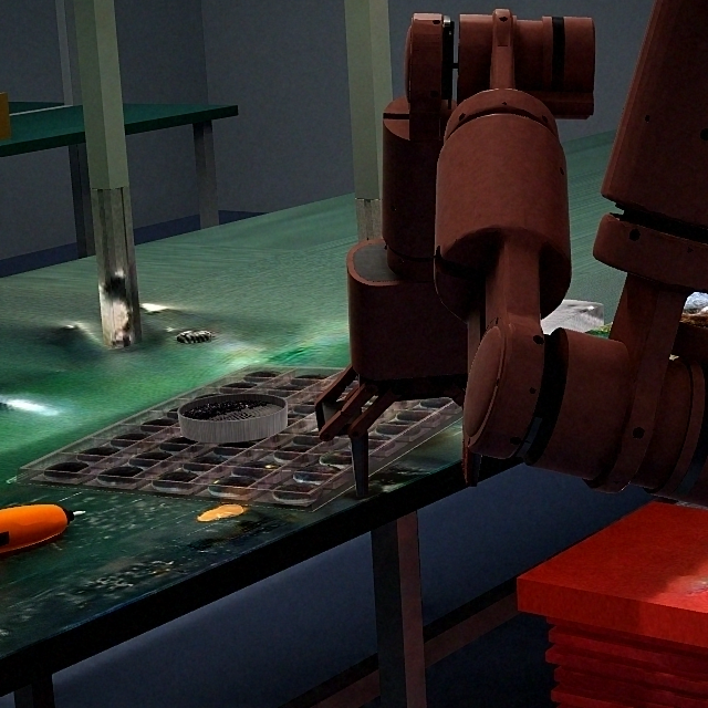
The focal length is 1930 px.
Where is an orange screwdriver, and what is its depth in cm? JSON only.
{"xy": [41, 522], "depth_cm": 165.4}
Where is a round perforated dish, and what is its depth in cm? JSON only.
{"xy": [216, 427], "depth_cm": 188.3}
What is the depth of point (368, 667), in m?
2.718
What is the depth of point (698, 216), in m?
0.843
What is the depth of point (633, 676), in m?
2.204
